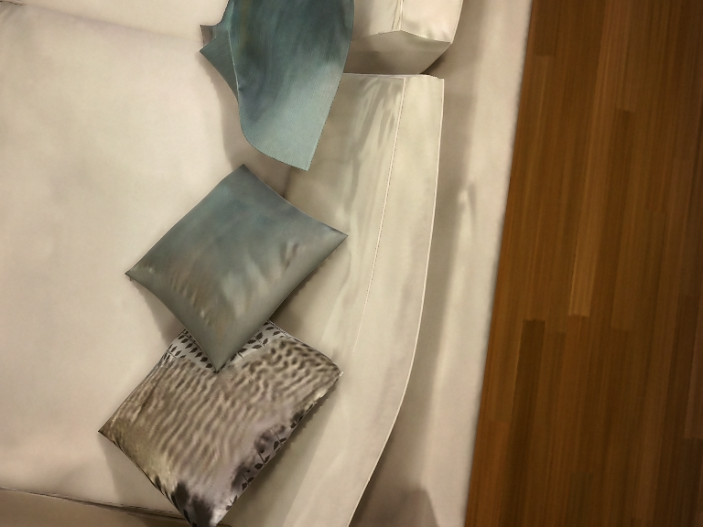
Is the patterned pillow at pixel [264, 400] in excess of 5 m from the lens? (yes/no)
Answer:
No
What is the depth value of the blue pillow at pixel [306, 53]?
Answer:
3.51 m
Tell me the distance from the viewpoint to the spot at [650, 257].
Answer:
4.48 m
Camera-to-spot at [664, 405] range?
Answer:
4.48 m
